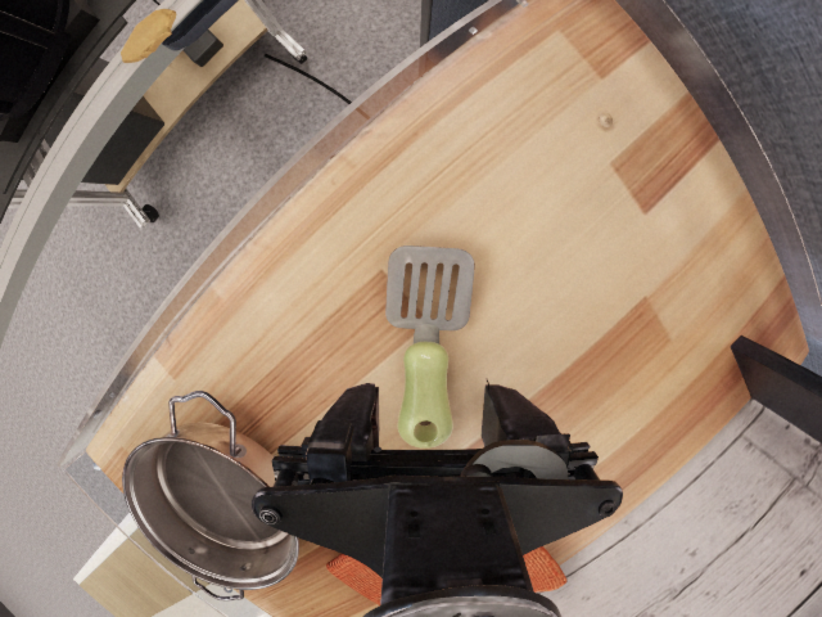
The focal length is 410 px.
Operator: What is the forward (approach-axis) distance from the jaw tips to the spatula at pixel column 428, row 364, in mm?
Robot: 7 mm ahead.
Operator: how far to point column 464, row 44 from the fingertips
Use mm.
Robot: I estimate 153 mm.
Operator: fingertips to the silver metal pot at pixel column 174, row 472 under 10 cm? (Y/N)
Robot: N
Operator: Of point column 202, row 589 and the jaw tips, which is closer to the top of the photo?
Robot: The jaw tips are closer to the top edge than point column 202, row 589.
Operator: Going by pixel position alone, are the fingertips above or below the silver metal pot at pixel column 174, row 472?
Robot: In the photo, the fingertips are above the silver metal pot at pixel column 174, row 472.
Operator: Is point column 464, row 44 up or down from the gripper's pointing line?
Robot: The gripper should go up.
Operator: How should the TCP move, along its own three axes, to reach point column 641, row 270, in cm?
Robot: Shift 10 cm to the right, 5 cm up and 2 cm forward.
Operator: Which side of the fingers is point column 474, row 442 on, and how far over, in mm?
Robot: 22 mm to the right, more or less.
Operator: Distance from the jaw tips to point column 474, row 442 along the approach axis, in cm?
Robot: 2 cm in the pointing direction.
